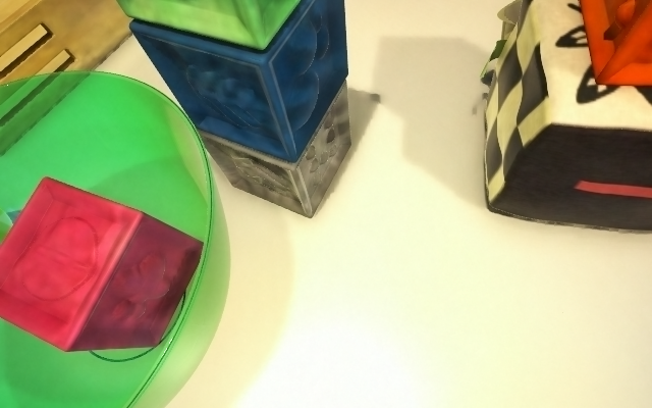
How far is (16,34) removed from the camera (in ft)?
0.739

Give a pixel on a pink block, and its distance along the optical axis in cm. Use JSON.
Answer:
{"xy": [88, 284], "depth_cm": 13.3}

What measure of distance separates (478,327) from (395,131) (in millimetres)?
117

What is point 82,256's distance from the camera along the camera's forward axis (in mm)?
135

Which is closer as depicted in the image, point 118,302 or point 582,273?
point 118,302

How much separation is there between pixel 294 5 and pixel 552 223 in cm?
15.8

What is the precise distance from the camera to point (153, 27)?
11.5 centimetres

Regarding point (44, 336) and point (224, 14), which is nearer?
point (224, 14)

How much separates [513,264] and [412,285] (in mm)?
50

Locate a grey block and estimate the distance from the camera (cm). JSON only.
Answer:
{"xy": [313, 176], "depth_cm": 18.4}

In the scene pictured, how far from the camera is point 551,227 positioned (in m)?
0.177

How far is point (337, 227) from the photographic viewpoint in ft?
0.627

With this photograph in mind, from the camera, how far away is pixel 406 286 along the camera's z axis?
17.3 centimetres

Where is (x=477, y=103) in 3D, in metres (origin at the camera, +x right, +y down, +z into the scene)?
(0.092, -0.061, 0.217)

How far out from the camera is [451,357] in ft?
0.514

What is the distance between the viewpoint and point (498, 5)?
0.831 feet

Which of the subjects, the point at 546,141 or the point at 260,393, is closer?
the point at 546,141

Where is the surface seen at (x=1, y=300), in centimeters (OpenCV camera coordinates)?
(-12.3, 3.7, 13.5)

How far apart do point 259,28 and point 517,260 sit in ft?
0.504
